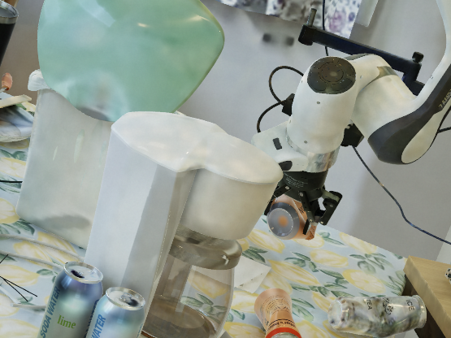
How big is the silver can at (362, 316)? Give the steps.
Actual span ≈ 15.8 cm
Opposite edges: (328, 318), (426, 315)
Apparent span = √((426 − 328)² + (318 − 315)²) = 98 px
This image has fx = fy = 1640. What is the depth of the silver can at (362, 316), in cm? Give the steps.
Depth = focal length × actual span ÷ apparent span = 1640 × 15.8 ÷ 98 = 264.4 cm
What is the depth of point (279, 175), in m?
2.154
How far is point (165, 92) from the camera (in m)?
2.347
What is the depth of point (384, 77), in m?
2.425
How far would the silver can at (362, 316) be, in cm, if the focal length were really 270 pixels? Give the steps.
Depth = focal length × actual span ÷ apparent span = 270 × 15.8 ÷ 98 = 43.5 cm
